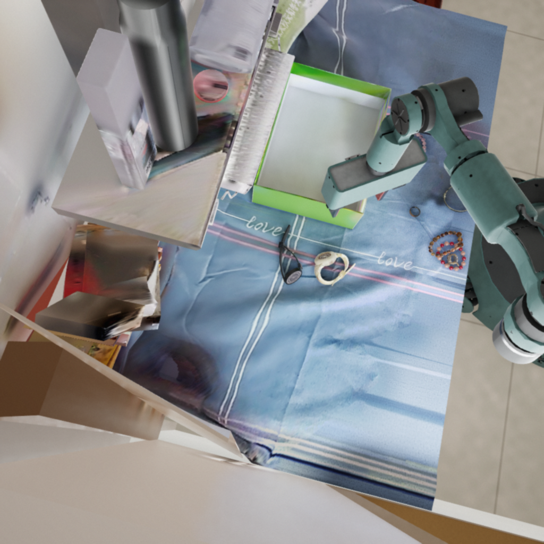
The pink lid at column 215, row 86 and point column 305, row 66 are 12 inches apart.
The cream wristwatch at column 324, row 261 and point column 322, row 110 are 13 inches apart.
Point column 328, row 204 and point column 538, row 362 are 47 inches apart.
